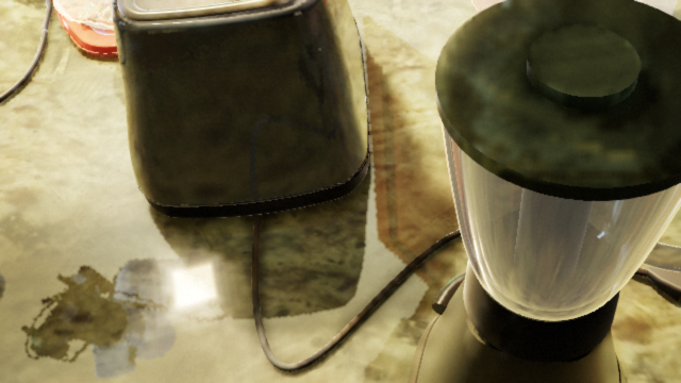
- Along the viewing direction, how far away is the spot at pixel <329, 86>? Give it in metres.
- Somewhere near 0.552 metres.
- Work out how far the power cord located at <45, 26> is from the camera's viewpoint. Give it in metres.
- Its depth is about 0.802 metres.
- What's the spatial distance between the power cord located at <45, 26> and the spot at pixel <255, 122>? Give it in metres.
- It comes to 0.362 metres.
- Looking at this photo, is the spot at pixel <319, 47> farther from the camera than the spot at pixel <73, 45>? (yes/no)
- No
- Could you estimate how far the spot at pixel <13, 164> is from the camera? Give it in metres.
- Close to 0.689 metres.
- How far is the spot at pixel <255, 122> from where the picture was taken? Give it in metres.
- Depth: 0.559 metres.
